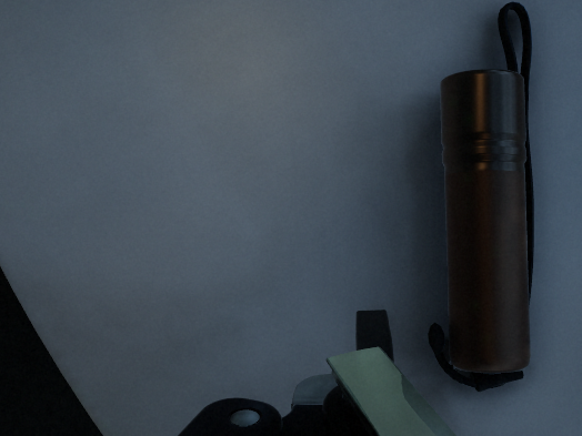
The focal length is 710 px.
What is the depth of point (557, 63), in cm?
24.3
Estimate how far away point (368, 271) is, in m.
0.237
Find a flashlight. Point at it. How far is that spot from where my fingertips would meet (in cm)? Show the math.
Where the fingertips would meet: pixel (489, 347), depth: about 16.9 cm
Flashlight: pixel (491, 318), depth: about 20.9 cm
Forward = object depth - fingertip depth = 20.9 - 16.9 = 4.0 cm
Right of the fingertips: about 0.8 cm
Down from the fingertips: about 0.0 cm
Total distance = sqrt(forward^2 + right^2 + down^2) = sqrt(4.0^2 + 0.8^2 + 0.0^2) = 4.1 cm
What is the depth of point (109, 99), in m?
0.244
